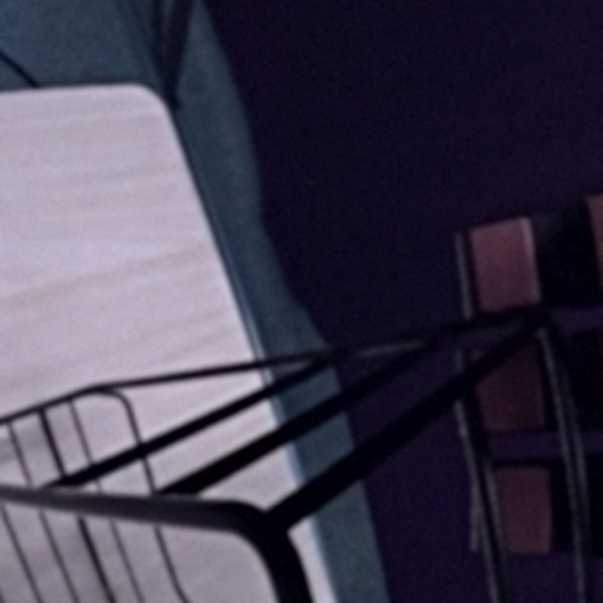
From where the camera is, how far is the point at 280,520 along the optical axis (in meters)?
0.065

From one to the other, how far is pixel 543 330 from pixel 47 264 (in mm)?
278

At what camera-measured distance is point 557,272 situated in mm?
171

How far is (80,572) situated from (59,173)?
0.233 metres

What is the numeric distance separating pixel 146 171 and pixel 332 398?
0.326m

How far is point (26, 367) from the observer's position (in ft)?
1.025

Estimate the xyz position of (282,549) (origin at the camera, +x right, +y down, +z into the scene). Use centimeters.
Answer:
(-0.1, 2.6, 6.4)

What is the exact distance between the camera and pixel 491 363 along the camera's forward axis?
11.3cm

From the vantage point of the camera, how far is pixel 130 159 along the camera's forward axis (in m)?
0.398

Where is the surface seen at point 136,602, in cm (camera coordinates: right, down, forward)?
(-9.0, 17.5, 32.9)

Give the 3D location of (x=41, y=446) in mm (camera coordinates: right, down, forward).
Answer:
(-136, 78, 309)

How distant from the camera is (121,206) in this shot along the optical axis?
15.12 inches

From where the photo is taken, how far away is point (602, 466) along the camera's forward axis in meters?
0.157

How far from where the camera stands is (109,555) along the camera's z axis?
32.3cm

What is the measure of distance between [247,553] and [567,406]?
1.003 feet

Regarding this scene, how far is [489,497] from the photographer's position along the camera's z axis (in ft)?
0.350

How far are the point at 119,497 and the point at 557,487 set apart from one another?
12.7 cm
